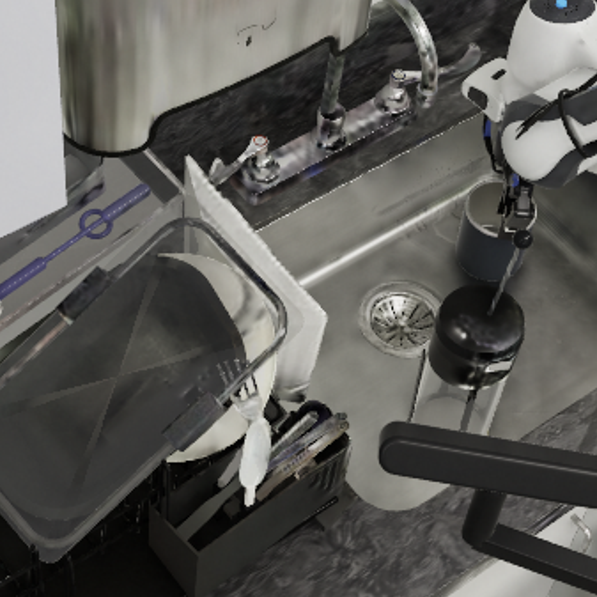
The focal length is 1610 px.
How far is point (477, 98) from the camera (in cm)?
180.9
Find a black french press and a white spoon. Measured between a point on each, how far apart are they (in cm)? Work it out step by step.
Black french press: at (452, 406), depth: about 178.1 cm
White spoon: at (254, 445), depth: about 147.4 cm
Gap across the image: about 19.3 cm
Depth gap = 178.1 - 147.4 = 30.7 cm
Straight-line distance = sqrt(gap across the image^2 + depth gap^2) = sqrt(19.3^2 + 30.7^2) = 36.3 cm
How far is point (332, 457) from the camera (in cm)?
155.4
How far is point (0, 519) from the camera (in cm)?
158.0
